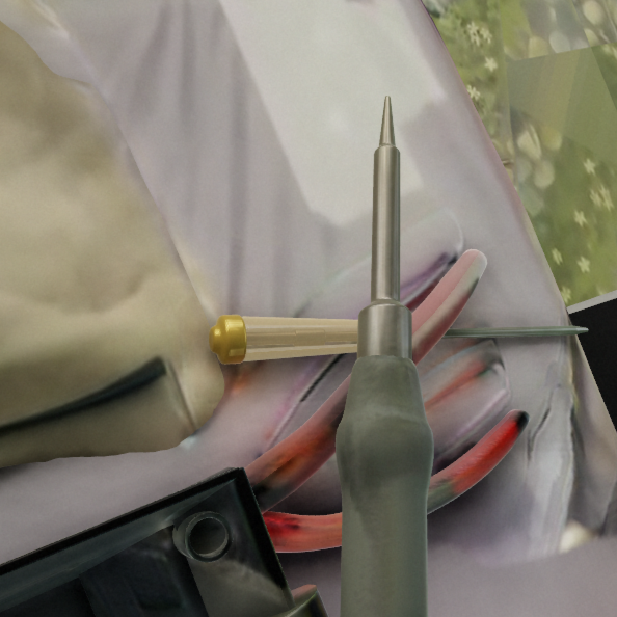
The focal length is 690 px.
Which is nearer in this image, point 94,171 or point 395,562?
point 395,562

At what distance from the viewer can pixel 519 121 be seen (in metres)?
1.039

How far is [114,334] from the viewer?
194mm

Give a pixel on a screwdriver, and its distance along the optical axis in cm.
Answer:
(233, 332), 20.4 cm

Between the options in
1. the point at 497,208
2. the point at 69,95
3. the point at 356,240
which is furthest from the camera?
the point at 497,208

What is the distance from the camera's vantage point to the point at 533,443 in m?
0.245

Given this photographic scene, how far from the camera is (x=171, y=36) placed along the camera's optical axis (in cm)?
23.5

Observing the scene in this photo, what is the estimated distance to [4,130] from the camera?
202 mm

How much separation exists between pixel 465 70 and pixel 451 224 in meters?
0.857

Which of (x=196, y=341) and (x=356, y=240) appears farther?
(x=356, y=240)

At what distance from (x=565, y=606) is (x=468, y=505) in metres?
0.053

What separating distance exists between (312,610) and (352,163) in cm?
14.9

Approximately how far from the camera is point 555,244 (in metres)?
1.005

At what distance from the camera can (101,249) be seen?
0.656ft

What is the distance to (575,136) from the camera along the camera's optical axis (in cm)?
106.7

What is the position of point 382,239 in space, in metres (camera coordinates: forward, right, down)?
(0.141, 0.015, -0.014)

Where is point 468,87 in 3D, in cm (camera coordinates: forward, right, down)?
(102.4, 23.7, -32.1)

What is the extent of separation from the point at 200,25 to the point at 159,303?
0.319ft
